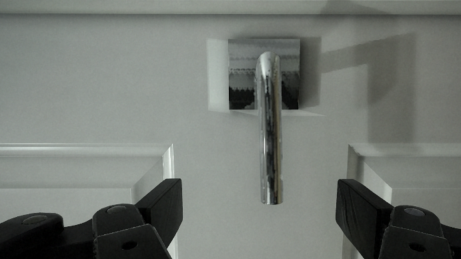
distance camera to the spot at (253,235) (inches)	10
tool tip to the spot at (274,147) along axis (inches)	2
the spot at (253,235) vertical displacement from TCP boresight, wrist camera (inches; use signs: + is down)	4
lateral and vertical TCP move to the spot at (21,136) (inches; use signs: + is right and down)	-9, -1
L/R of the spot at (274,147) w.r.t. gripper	right
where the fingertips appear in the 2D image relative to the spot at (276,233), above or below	above
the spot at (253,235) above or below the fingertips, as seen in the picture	below
